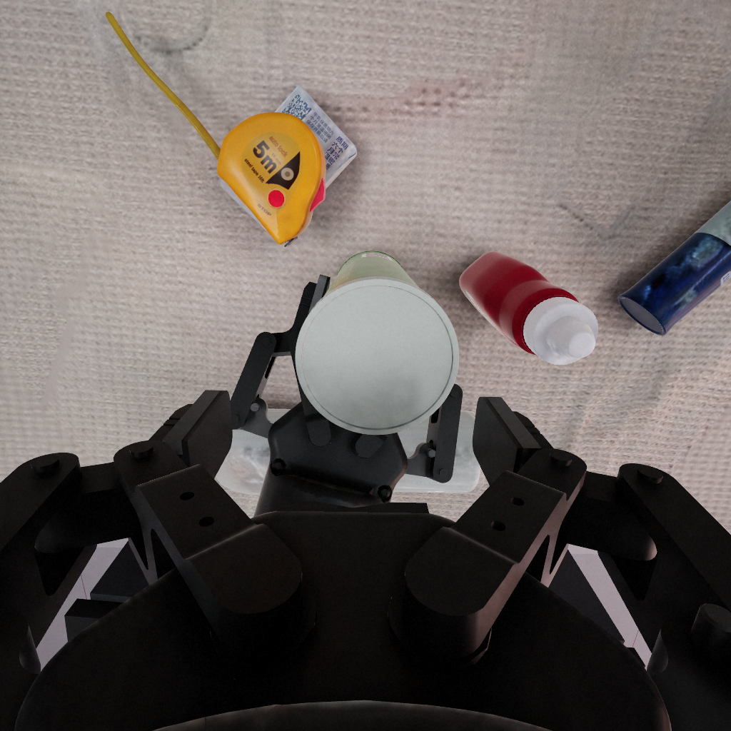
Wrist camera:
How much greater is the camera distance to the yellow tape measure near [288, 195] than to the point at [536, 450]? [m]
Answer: 0.173
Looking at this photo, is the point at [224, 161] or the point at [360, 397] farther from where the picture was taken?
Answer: point at [224, 161]
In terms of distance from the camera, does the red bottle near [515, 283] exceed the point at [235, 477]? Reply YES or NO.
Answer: NO
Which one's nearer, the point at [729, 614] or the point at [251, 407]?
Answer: point at [729, 614]
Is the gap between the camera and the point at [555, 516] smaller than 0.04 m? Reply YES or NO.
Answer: NO
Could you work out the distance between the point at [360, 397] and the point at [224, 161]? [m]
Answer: 0.196
